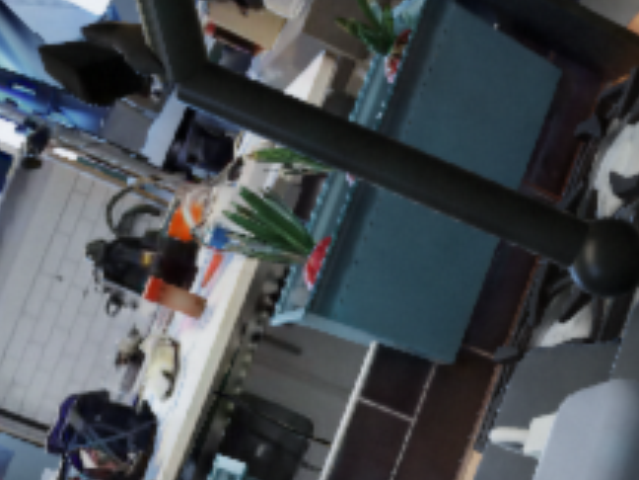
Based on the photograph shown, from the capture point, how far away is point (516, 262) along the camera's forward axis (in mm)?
975

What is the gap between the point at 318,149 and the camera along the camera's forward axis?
409 millimetres

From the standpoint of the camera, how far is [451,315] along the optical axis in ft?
3.036

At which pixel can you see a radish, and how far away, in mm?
[261, 220], 932 mm

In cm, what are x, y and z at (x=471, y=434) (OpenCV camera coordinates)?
(11.4, 14.4, 95.3)

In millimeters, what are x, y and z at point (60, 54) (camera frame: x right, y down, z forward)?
(-79, -56, 409)

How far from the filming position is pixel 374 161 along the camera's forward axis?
0.406m

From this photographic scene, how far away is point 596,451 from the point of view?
0.332 m

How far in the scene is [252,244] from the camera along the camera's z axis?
0.916 m

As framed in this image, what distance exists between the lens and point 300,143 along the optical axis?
0.410 metres

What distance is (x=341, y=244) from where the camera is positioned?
90.0cm
